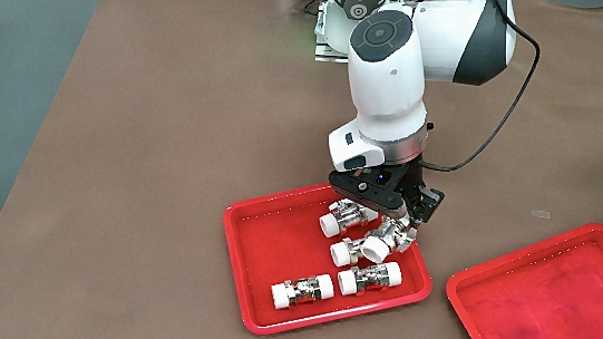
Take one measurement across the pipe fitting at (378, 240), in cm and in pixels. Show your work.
Physical size ≈ 8.8 cm
Edges: (361, 249), (410, 225)
Size in the image = sqrt((410 - 361)^2 + (249 - 225)^2) = 55 px
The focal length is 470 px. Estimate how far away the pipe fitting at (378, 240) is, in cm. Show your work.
Depth = focal length * physical size / size in the image = 470 * 8.8 / 55 = 75.2 cm
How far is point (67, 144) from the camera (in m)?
1.051
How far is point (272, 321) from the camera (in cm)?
83.3
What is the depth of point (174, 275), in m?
0.888
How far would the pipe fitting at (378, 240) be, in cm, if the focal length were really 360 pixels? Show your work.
Depth = focal length * physical size / size in the image = 360 * 8.8 / 55 = 57.6 cm
